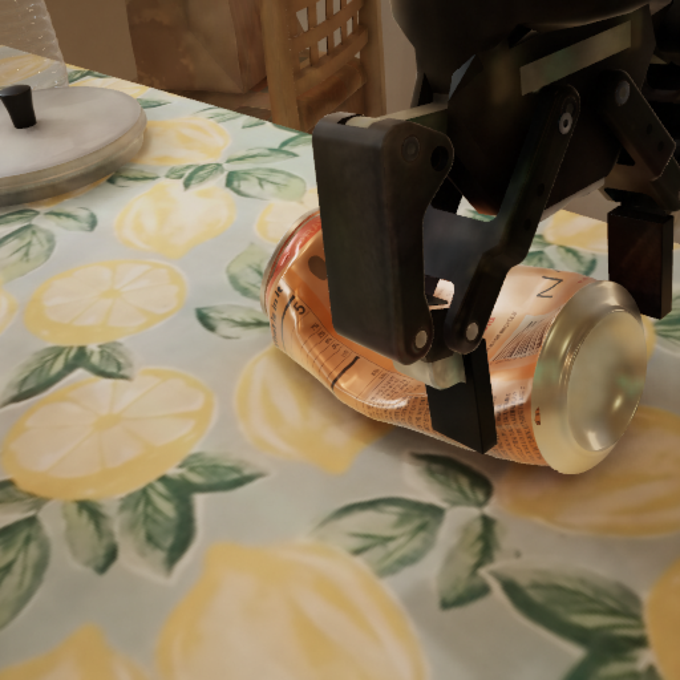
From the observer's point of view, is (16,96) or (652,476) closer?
(652,476)

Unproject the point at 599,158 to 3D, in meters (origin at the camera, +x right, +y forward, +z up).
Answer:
(0.074, 0.243, 0.052)

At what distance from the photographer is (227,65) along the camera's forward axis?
1.469m

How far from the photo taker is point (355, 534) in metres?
0.277

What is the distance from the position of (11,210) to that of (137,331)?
0.166 m

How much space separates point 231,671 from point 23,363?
0.619ft

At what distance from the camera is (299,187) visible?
0.483 m

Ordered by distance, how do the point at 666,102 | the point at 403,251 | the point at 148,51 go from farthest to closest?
the point at 148,51 > the point at 666,102 > the point at 403,251

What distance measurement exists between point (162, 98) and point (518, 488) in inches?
17.57

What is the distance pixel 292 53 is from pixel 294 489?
116.8 cm

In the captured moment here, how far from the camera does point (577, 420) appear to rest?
27.7 centimetres

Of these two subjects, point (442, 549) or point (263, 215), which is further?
point (263, 215)

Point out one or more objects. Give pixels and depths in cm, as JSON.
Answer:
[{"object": "small saucepan lid", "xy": [64, 122], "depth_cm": 54.1}]

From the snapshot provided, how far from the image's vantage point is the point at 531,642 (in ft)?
0.786

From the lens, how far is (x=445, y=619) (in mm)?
248

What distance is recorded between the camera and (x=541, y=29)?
0.637 feet

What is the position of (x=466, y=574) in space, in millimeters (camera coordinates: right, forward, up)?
(39, 260, -72)

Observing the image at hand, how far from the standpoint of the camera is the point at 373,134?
7.44 inches
